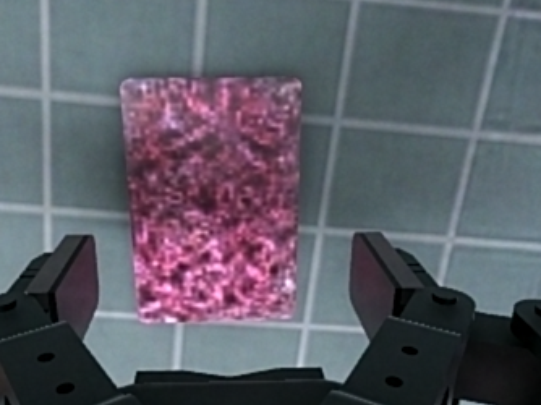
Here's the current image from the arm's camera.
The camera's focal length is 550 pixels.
How wide does the hand have to open to take the playing card at (245,180) in cm? Answer in JSON.
Answer: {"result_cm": 6}
How long is the playing card at (245,180), measured along its longest visible side in cm? Answer in JSON.
Answer: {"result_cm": 9}
Camera distance of the playing card at (245,180) in cm? Answer in JSON.
Answer: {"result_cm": 18}
